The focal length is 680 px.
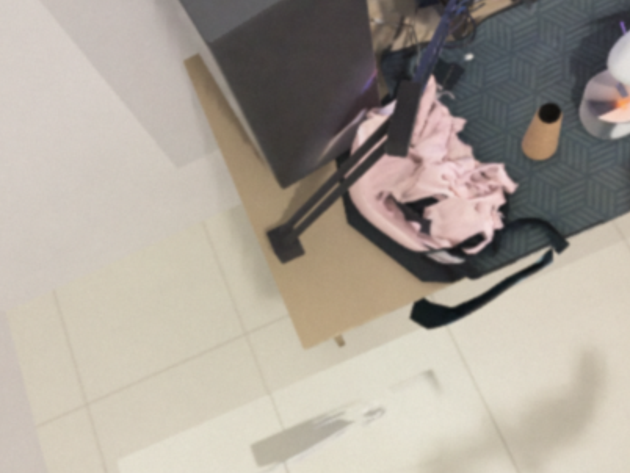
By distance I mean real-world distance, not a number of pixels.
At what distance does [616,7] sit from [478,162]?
36.2 cm

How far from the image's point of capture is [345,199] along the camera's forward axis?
44.95 inches

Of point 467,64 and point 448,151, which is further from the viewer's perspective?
point 467,64

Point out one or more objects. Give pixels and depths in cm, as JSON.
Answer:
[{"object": "black strap", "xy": [422, 307], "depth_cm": 110.3}, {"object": "tan tube", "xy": [546, 116], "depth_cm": 106.1}]

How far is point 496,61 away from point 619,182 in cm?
28.6

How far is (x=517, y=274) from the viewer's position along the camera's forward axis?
1.108 m

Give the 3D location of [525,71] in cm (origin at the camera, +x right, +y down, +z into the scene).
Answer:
(35.1, -26.9, 116.7)

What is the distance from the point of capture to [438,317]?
1125 millimetres

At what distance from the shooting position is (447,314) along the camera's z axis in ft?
3.705

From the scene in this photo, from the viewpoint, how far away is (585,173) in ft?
3.581

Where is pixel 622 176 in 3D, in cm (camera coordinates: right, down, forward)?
(47.7, -9.0, 108.0)

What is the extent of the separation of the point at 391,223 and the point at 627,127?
383 mm

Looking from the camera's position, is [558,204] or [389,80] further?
[389,80]

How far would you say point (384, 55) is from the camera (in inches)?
45.82

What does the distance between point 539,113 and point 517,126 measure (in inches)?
4.59

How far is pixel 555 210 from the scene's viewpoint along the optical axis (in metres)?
1.079

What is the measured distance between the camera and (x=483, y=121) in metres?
1.149
